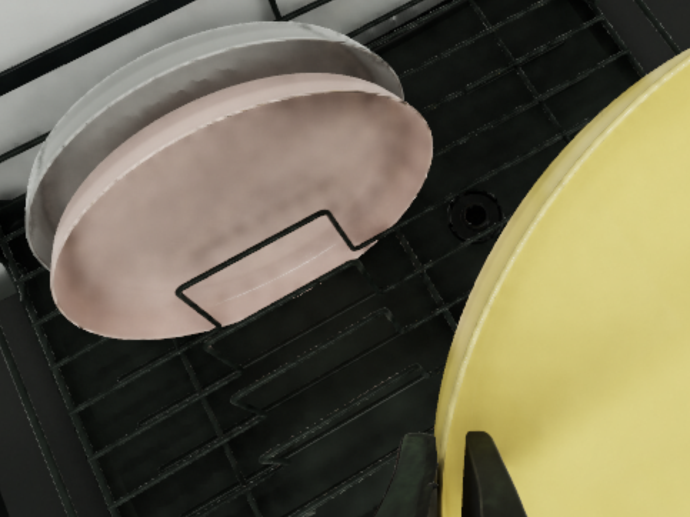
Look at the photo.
Comparing the point at (569,344) and the point at (330,193), the more distant object is the point at (330,193).
The distance between the camera and the point at (79,359) comes out to 40.9 cm.
Measured from the camera, the point at (63,177) is 28.9 cm away.
With the point at (156,67) set to zero depth, the point at (135,503) sits at 14.5 cm.
The point at (422,294) lies at roughly 38.6 cm from the camera.
